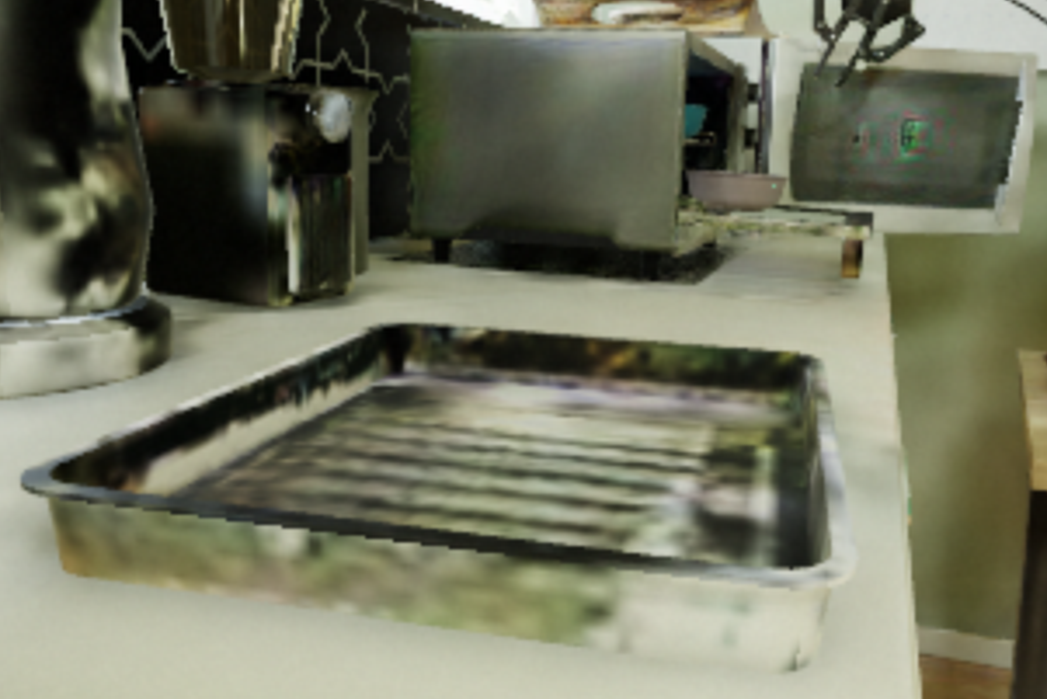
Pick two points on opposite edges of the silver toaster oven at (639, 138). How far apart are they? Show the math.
True size: about 27.0 cm
Opposite edges: (629, 277), (648, 28)
Apparent size = sqrt((648 - 629)^2 + (277 - 28)^2) = 250 px
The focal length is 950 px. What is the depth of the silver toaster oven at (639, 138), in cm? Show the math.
Distance = focal length * true size / apparent size = 950 * 27.0 / 250 = 102.6 cm
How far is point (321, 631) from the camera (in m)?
0.26
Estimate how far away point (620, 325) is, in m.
0.73
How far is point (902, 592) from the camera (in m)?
0.30
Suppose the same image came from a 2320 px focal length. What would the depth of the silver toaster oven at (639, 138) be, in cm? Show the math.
Distance = focal length * true size / apparent size = 2320 * 27.0 / 250 = 250.6 cm
